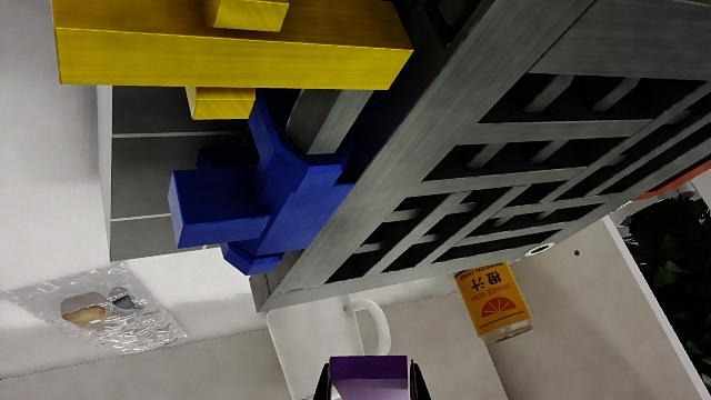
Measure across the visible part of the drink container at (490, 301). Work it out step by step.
Actual size ~ 6.3 cm
Opposite edges: (467, 311), (519, 290)
Apparent size = sqrt((519 - 467)**2 + (311 - 290)**2) = 56 px
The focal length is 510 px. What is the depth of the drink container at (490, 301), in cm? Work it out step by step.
Depth = focal length * actual size / apparent size = 510 * 6.3 / 56 = 57.4 cm
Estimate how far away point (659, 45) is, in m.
0.101
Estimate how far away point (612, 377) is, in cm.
57.6
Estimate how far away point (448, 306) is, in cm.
72.5
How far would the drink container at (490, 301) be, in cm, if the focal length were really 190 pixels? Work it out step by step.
Depth = focal length * actual size / apparent size = 190 * 6.3 / 56 = 21.4 cm
